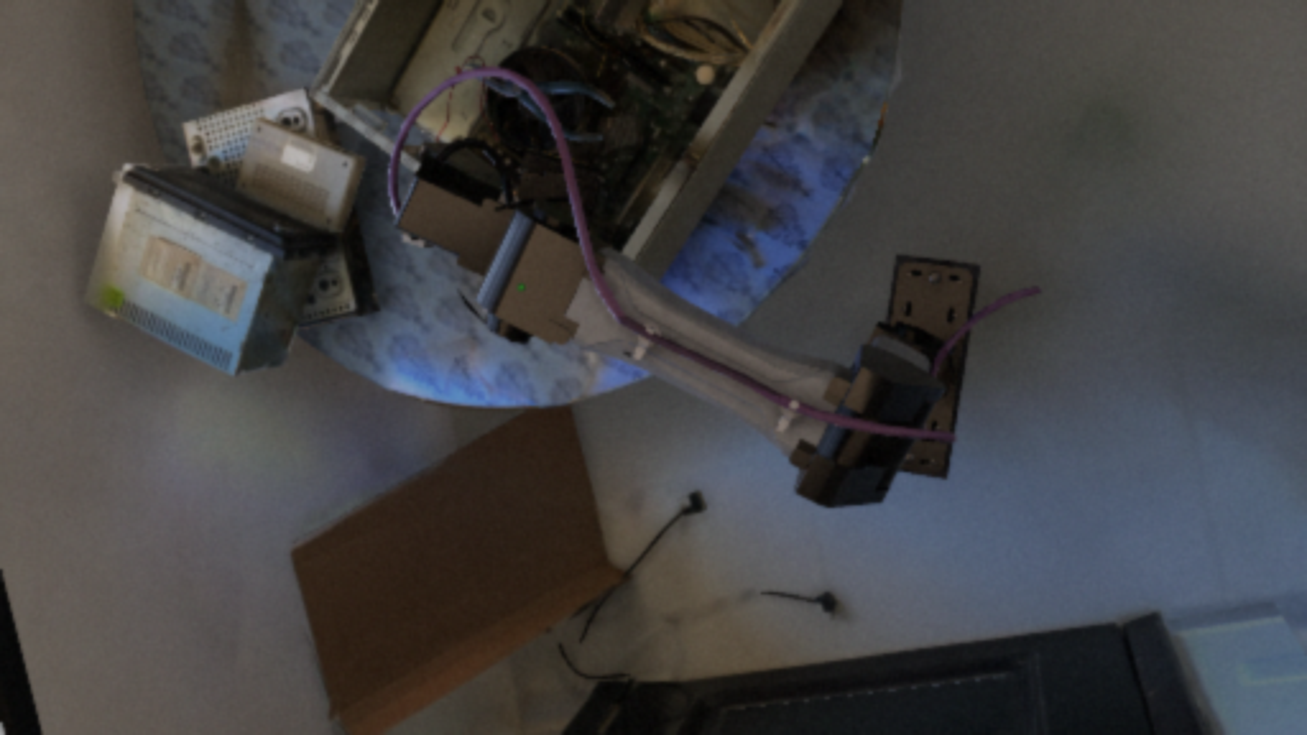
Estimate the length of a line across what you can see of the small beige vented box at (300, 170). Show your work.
Physical span ≈ 8.3 cm
Opposite edges: (284, 211), (314, 138)
Span in the image = sqrt((314 - 284)^2 + (211 - 138)^2) = 79 px
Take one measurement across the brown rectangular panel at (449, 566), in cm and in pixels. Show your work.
Physical span ≈ 30.4 cm
Opposite edges: (400, 480), (502, 658)
Span in the image = sqrt((502 - 400)^2 + (658 - 480)^2) = 205 px
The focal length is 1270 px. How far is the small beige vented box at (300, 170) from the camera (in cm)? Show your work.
Distance = focal length * physical span / span in the image = 1270 * 8.3 / 79 = 133.4 cm
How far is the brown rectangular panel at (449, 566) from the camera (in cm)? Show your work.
Distance = focal length * physical span / span in the image = 1270 * 30.4 / 205 = 188.3 cm
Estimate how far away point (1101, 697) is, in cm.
163.7
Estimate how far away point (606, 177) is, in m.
1.278
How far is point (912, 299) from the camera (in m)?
1.211
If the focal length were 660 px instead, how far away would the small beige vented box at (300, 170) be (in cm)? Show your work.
Distance = focal length * physical span / span in the image = 660 * 8.3 / 79 = 69.3 cm
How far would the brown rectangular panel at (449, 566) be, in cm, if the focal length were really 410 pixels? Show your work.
Distance = focal length * physical span / span in the image = 410 * 30.4 / 205 = 60.8 cm
